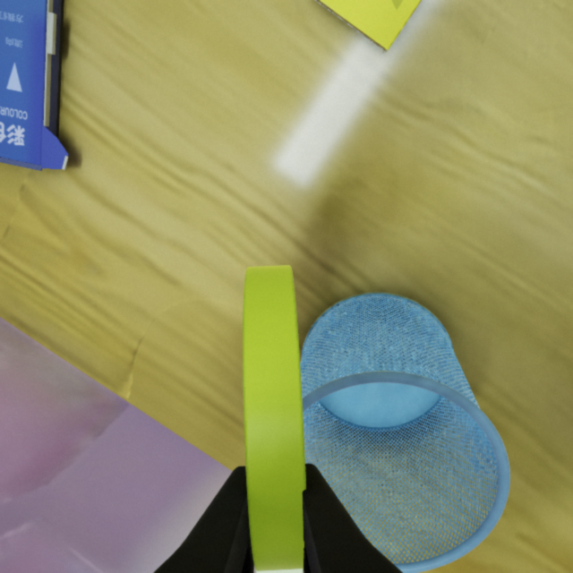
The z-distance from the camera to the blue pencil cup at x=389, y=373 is 0.184 meters.
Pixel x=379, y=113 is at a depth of 0.253 meters.
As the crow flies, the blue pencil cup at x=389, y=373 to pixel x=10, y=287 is 0.237 meters.
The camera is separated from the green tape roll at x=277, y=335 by 0.098 meters.
